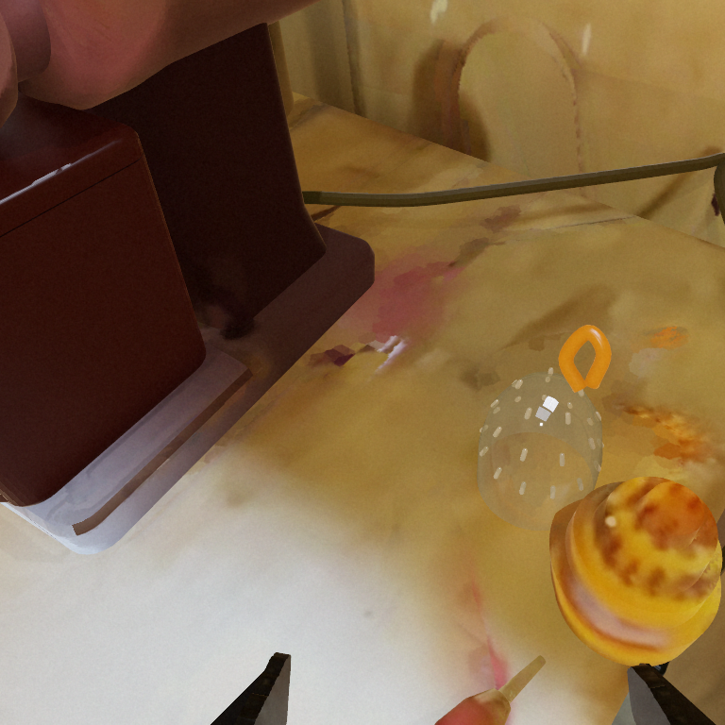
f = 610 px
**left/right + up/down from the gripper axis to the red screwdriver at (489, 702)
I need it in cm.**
To line the gripper up with the red screwdriver at (489, 702) in its own frame, it should move 1.0 centimetres right and 5.6 centimetres down.

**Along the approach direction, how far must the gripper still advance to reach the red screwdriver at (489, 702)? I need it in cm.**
Something like 5.7 centimetres.

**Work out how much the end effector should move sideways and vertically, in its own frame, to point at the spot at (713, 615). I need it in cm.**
The in-plane displacement from the gripper axis to the spot at (713, 615) amounts to 8.3 centimetres right and 3.8 centimetres down.

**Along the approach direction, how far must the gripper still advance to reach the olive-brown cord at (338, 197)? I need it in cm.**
Something like 23.3 centimetres.

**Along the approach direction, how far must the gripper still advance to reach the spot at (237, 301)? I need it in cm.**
Something like 18.2 centimetres.

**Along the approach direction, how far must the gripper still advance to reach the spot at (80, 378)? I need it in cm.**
Something like 10.3 centimetres.

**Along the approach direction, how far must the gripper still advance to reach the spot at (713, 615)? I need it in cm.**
Something like 7.3 centimetres.

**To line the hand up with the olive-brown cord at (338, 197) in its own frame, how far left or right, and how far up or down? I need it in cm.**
Move the gripper 6.0 centimetres left and 10.4 centimetres up.

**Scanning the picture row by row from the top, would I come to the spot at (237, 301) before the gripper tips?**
Yes.

